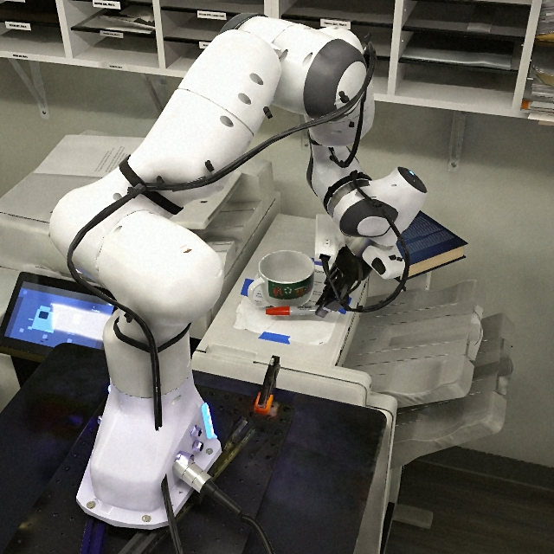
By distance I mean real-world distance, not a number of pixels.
Q: Measure the straight-line distance from point (516, 261) to point (202, 401).
A: Around 122 centimetres.
Q: What's the distance to point (242, 346) from the camera position?
A: Around 150 centimetres.
Q: Which is farther out, point (79, 46) or point (516, 261)?
A: I'd go with point (516, 261).
Q: Which of point (497, 410) or point (467, 136) is the shorter distance from the camera?
A: Pretty sure it's point (497, 410).
Q: Looking at this photo, what's the depth of point (133, 84)?
A: Roughly 204 centimetres from the viewpoint.
Q: Compute the depth of point (202, 401) in camera coordinates.
A: 104 centimetres.
